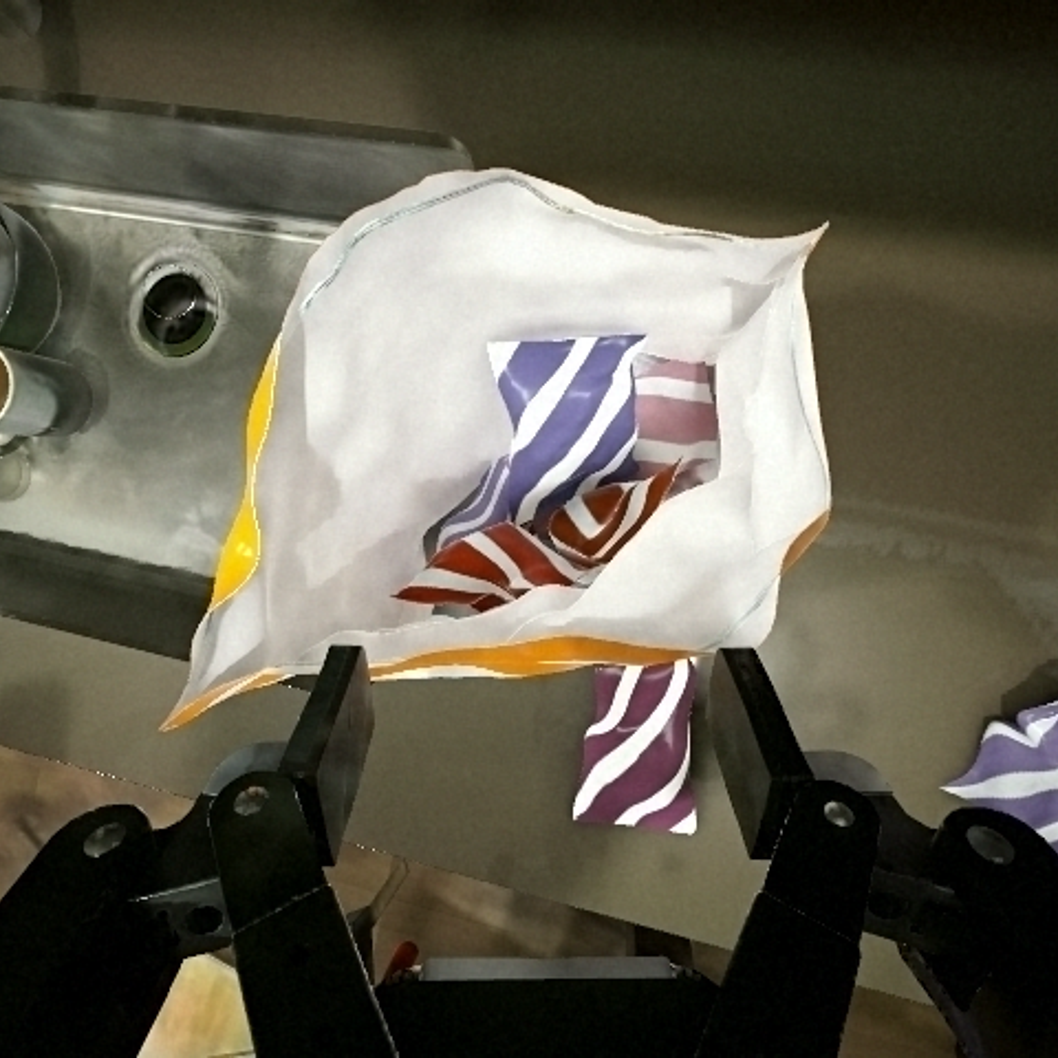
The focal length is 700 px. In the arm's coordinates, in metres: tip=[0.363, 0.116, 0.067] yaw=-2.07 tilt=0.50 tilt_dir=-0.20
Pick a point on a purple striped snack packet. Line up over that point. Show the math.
Purple striped snack packet: at (1054, 752)
Going straight down, the gripper lands at: (581, 608)
Gap right in the image ≈ 0.241 m
Gap up in the image ≈ -0.089 m
Image right, in the arm's axes = (cos(yaw), sin(yaw)) = (cos(-2.07), sin(-2.07)) = (-0.479, -0.878)
Image up, in the arm's axes = (-sin(yaw), cos(yaw)) = (0.878, -0.479)
Move = gap right × image right + gap up × image up = 0.241 × (-0.479, -0.878) + (-0.089) × (0.878, -0.479) = (-0.194, -0.169) m
Target = tip + move = (0.363, 0.116) + (-0.194, -0.169) = (0.169, -0.053) m
Length of the move = √((-0.194)² + (-0.169)²) = 0.257 m
Already lined up (within 0.02 m)? 0.257 ≥ 0.02, so no
